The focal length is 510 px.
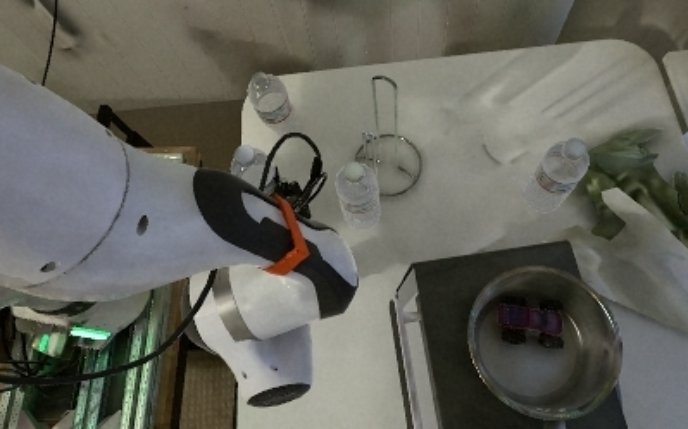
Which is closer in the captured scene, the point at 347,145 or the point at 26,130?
the point at 26,130

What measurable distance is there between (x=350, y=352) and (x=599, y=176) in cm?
50.6

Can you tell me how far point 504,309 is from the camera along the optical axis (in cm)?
58.1

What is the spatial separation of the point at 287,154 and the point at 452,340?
49.0cm

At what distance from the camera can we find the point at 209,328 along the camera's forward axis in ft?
1.66

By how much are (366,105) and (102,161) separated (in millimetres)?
737

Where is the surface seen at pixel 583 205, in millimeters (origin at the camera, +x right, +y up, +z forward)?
(408, 17, 873)

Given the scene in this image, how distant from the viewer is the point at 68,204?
0.876 ft

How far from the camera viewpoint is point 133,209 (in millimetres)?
308

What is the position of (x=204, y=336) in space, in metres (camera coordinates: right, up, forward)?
(-0.137, -0.118, 0.511)

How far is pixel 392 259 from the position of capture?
0.88 m

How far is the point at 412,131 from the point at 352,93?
14.4 cm

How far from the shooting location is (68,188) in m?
0.27

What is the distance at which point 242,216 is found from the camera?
1.205 feet

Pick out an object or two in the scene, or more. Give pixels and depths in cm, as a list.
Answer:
- crumpled whitish wrapper (662, 293): 77.4 cm
- toy truck (535, 323): 57.0 cm
- silver saucepan (571, 390): 58.5 cm
- clear water bottle (549, 192): 78.7 cm

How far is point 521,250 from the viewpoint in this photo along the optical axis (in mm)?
653

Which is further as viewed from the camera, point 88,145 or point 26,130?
point 88,145

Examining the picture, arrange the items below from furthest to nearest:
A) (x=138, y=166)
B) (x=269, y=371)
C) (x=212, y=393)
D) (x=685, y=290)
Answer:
(x=212, y=393), (x=685, y=290), (x=269, y=371), (x=138, y=166)
